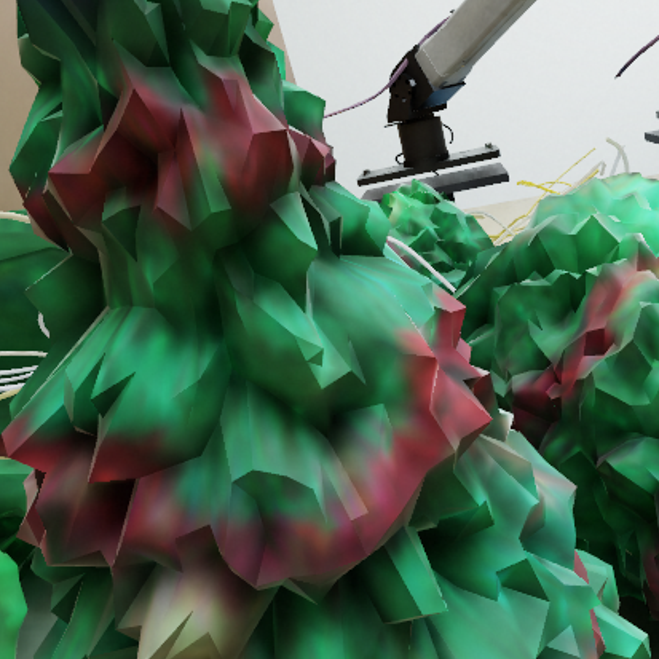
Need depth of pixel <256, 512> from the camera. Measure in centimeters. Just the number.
5.0

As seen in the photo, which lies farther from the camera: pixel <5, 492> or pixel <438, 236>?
pixel <438, 236>

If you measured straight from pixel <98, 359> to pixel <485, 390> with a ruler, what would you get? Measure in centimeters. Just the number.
4.2

